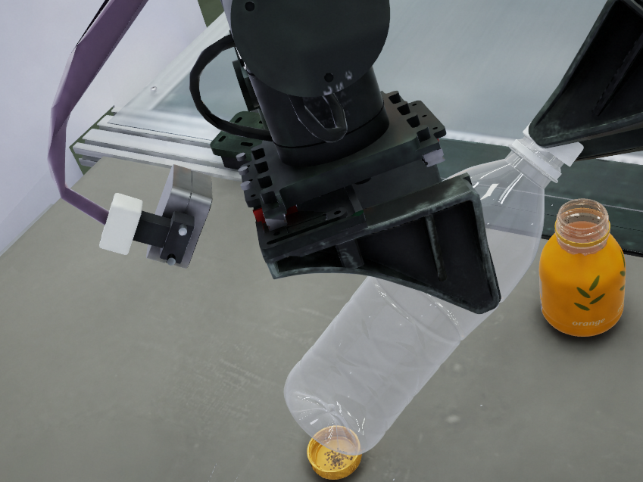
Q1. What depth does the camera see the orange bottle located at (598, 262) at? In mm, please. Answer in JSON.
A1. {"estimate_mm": 606}

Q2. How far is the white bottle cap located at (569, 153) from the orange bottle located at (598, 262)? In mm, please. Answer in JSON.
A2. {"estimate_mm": 215}

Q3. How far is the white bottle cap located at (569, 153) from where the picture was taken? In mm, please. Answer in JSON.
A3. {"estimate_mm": 415}

